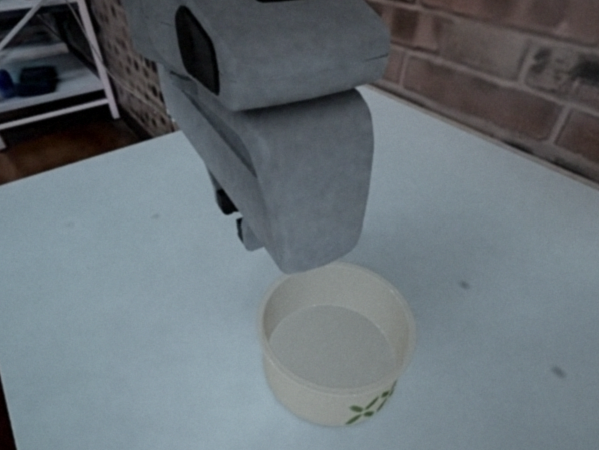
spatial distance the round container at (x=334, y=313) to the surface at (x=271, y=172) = 21.4 cm.
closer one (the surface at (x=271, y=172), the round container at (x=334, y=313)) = The surface at (x=271, y=172).
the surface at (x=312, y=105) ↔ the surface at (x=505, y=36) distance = 47.8 cm.
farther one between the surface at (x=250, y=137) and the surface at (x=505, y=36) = The surface at (x=505, y=36).
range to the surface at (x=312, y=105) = 14.4 cm.
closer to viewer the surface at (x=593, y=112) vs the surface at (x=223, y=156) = The surface at (x=223, y=156).
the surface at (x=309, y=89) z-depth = 13.1 cm.
